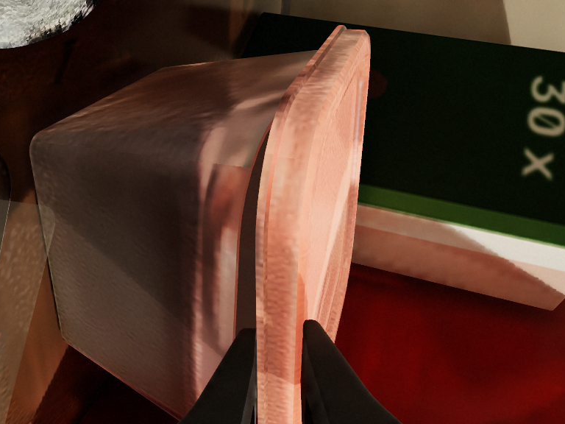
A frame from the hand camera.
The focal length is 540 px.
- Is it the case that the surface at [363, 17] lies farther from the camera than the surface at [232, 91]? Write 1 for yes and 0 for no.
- 1
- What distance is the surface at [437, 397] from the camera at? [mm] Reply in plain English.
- In this image, the depth of the surface at [437, 397] is roughly 200 millimeters.
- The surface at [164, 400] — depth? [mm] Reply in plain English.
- From where the picture was taken, the surface at [164, 400] is about 141 millimeters away.
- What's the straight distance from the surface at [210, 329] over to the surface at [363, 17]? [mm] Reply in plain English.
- The surface at [363, 17] lies at a distance from the surface at [210, 329] of about 248 millimeters.
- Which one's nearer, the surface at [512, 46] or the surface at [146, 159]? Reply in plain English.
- Of the surface at [512, 46] and the surface at [146, 159], the lower depth value goes to the surface at [146, 159].
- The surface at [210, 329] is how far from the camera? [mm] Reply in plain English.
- The z-distance from the camera to the surface at [210, 329] is 118 millimeters.
